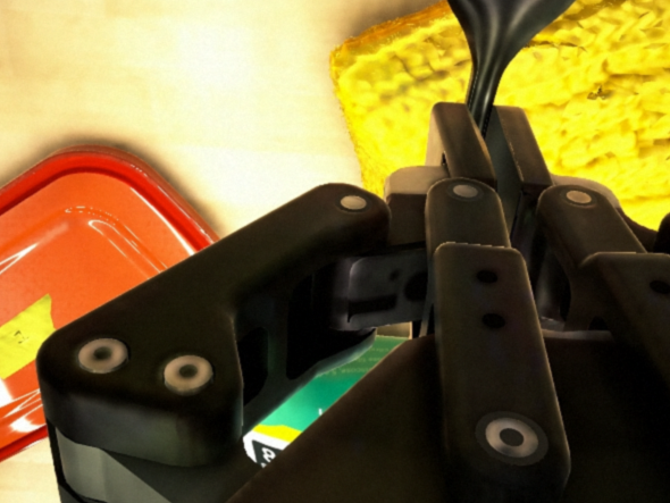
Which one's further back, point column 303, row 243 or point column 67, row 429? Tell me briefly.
Point column 303, row 243, it's more distant.
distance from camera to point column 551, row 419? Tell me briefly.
Approximately 0.077 m.
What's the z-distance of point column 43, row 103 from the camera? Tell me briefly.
Roughly 0.322 m.
